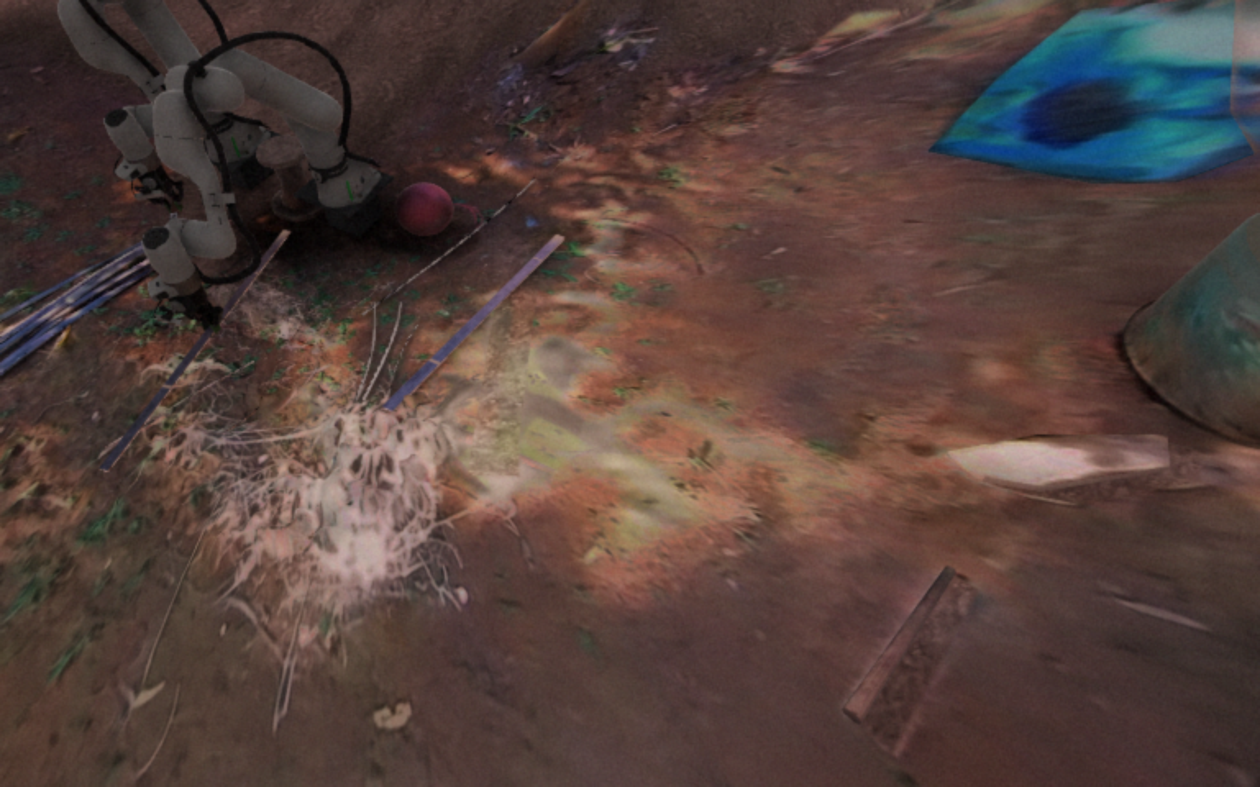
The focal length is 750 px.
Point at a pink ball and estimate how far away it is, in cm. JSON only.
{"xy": [435, 209], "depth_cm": 253.9}
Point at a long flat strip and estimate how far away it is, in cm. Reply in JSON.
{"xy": [186, 359], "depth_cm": 213.9}
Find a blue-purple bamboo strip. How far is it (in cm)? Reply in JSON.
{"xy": [474, 318], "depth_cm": 234.4}
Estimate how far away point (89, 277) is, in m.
2.46
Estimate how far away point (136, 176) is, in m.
2.35
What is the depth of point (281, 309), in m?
2.38
